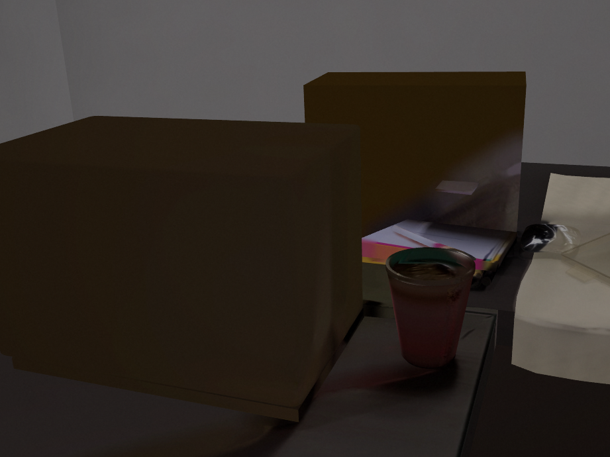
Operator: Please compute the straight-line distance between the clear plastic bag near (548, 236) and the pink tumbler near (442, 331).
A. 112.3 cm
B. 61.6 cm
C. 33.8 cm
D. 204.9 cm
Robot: C
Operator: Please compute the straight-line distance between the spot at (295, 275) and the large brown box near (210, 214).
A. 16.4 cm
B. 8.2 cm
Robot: B
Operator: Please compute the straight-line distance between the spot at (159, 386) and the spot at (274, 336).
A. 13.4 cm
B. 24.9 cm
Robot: A
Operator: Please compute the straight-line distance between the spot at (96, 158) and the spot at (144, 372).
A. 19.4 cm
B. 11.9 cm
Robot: A
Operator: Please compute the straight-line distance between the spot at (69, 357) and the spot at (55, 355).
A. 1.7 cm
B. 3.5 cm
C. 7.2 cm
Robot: A
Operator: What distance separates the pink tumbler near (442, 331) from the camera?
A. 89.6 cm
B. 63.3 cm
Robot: B
